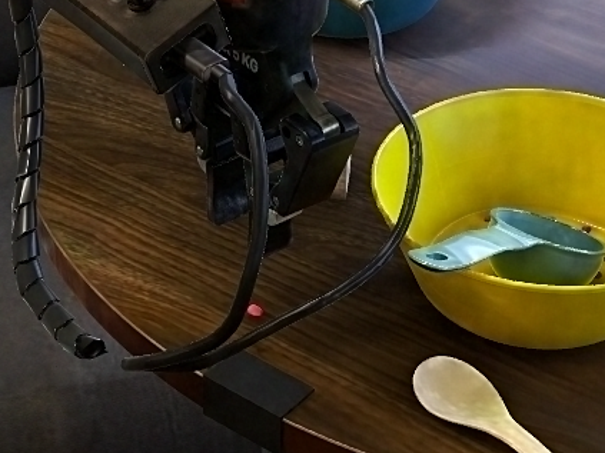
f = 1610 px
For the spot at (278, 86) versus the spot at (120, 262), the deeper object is the spot at (120, 262).
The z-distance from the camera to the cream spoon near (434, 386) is 30.8 inches.
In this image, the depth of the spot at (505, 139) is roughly 35.0 inches.
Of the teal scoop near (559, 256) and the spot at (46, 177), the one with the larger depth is the spot at (46, 177).
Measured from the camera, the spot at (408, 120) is 24.5 inches away.
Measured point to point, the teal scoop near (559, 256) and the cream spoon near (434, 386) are 3.6 inches apart.
